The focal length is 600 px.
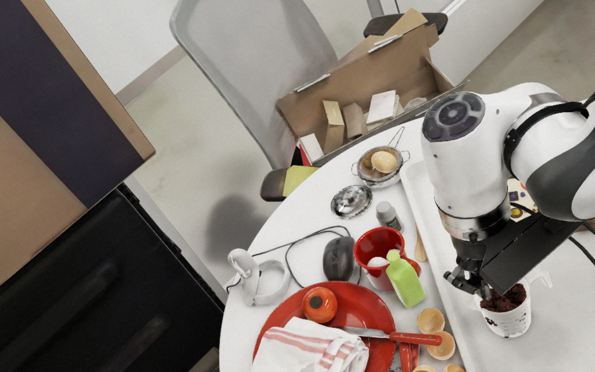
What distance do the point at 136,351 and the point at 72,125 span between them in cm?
59.8

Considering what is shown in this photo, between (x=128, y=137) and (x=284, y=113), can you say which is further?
(x=284, y=113)

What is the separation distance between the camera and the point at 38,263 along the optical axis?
1209 mm

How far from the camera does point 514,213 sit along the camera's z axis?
3.386 feet

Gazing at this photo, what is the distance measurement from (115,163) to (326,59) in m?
0.81

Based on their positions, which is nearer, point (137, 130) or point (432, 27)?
point (137, 130)

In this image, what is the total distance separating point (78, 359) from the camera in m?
1.34

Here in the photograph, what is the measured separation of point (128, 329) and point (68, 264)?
0.24 m

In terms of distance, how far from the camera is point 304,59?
5.715ft

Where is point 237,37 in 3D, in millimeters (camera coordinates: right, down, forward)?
(-156, -385, 1552)

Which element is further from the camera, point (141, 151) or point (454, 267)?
point (141, 151)

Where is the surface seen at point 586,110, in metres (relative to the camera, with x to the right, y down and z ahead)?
(0.314, -0.082, 0.649)

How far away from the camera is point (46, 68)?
1.06 meters

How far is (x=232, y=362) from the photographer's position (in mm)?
1087

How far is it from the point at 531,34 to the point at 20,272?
87.39 inches

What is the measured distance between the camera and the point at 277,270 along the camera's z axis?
1.20 metres

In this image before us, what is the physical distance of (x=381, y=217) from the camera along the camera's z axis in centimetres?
111.0
